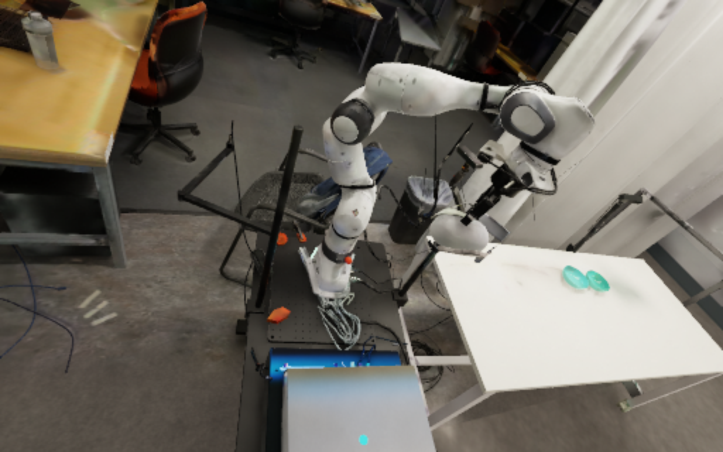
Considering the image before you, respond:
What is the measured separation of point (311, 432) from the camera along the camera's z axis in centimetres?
87.8

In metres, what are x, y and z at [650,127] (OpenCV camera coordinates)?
(1.724, -0.586, 2.093)

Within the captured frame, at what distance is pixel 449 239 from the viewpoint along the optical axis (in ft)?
2.968

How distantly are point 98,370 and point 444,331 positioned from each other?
6.242ft

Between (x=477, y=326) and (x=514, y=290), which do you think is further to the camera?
(x=514, y=290)

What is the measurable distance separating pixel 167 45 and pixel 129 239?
44.11 inches

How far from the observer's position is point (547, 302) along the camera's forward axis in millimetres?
1761

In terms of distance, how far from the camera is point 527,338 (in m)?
1.551

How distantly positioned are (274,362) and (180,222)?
1.571 m

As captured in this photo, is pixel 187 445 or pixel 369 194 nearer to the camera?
pixel 369 194

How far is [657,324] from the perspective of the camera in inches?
77.28

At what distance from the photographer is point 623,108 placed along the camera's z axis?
71.68 inches

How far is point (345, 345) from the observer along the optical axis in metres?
1.226

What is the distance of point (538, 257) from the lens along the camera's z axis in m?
2.008

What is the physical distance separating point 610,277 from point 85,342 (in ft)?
9.309

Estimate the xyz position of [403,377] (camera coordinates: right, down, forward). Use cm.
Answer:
(12.6, 46.1, 106.4)

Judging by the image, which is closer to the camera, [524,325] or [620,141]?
[524,325]
